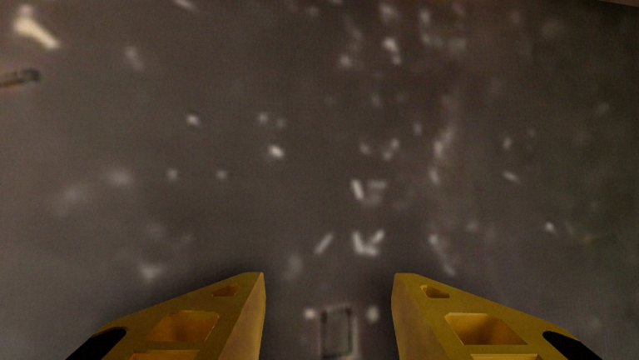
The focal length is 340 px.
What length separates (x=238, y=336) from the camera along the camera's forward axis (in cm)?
6.8

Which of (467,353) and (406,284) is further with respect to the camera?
(406,284)

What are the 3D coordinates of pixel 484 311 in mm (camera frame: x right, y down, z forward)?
(34, 27, 70)

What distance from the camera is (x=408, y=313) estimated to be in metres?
0.079

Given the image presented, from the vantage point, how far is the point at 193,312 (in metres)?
0.071

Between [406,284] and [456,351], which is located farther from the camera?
[406,284]

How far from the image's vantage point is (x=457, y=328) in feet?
0.236

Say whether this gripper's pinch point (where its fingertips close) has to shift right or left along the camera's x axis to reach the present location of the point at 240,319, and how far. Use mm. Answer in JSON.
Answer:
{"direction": "left", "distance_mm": 18}

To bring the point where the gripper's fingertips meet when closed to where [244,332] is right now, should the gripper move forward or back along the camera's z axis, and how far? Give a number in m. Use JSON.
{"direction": "back", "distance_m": 0.021}

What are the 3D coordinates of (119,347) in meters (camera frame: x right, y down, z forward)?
(-0.035, 0.029, 0.059)

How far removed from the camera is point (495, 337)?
69 millimetres

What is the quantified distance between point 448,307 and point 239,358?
0.045 metres

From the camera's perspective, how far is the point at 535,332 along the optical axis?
6.3 centimetres

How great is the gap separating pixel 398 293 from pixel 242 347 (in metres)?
0.041

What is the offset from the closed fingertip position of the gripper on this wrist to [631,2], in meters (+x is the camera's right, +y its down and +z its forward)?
(0.108, -0.092, 0.026)

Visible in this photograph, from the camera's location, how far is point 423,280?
8.4 centimetres

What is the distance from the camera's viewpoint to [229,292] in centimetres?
8.2

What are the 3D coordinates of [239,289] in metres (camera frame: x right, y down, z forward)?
(-0.019, 0.026, 0.080)

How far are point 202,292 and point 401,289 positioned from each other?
48mm

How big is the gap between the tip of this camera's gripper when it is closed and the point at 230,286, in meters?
0.027

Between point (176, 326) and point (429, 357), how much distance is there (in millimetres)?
52

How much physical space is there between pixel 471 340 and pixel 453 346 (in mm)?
19

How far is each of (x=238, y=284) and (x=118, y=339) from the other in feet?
0.089

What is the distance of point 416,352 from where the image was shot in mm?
74

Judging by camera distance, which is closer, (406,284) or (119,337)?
(119,337)
